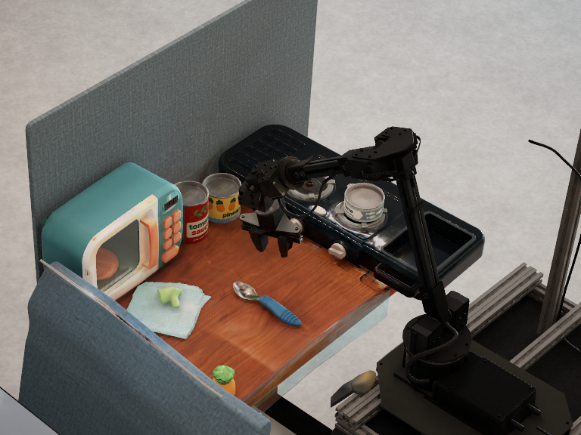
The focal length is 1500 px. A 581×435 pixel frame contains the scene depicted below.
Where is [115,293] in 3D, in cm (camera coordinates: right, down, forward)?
(-27.3, 11.9, 234.3)

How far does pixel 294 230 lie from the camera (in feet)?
7.581

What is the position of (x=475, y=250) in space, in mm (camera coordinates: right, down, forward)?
(302, 54, 2453)

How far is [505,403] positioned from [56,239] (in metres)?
0.715

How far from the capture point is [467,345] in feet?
7.013

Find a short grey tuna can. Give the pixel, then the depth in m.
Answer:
(368, 198), 2.477 m

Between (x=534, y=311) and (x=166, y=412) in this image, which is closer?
(x=166, y=412)

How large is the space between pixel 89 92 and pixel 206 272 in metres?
0.364

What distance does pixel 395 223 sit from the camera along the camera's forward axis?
8.125 feet

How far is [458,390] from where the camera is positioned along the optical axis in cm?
211.6

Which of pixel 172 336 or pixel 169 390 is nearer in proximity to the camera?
pixel 169 390

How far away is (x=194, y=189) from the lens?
2.465 m

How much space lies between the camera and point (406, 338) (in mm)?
2148

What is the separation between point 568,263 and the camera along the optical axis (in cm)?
226.8

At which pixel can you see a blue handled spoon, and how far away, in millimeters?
(280, 313), 2337 millimeters

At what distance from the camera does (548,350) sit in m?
2.303

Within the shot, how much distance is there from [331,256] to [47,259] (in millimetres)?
470

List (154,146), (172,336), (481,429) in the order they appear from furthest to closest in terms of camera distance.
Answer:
(154,146), (172,336), (481,429)

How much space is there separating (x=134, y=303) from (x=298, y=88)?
58.7 cm

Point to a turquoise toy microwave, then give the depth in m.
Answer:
(91,232), 2.253 m
